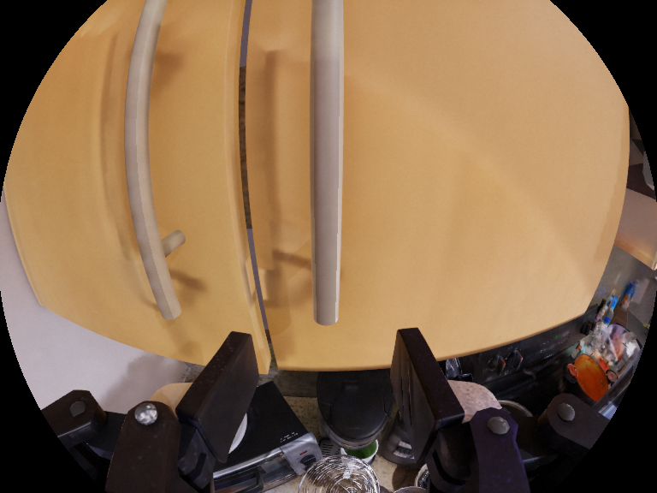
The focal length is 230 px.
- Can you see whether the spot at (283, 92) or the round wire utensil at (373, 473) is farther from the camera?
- The round wire utensil at (373, 473).
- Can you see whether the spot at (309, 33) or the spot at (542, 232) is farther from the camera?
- The spot at (542, 232).
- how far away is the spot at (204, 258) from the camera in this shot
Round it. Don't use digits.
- Eleven centimetres.
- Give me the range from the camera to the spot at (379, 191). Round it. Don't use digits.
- Eleven centimetres.
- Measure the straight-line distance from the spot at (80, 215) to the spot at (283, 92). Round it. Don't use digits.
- Seventeen centimetres.
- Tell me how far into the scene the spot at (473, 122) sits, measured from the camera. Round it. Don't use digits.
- Nine centimetres.
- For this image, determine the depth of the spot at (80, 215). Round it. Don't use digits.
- Ten centimetres.
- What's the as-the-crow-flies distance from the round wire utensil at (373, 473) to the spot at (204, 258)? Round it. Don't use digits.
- Forty-four centimetres.
